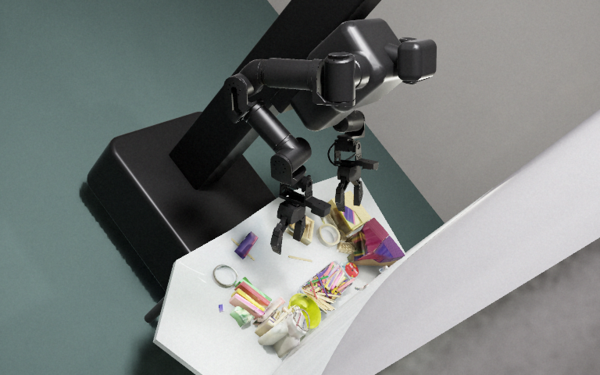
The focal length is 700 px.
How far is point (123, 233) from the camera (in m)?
2.600
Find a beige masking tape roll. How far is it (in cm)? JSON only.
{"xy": [337, 239], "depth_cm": 272.4}
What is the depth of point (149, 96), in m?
3.272
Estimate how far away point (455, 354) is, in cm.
189.3
